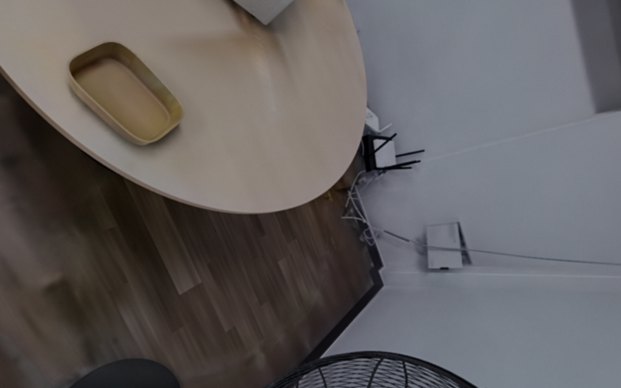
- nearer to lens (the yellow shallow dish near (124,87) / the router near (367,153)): the yellow shallow dish
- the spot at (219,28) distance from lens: 78.0cm
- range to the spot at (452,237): 168.3cm
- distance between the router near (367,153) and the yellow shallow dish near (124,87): 127.0cm
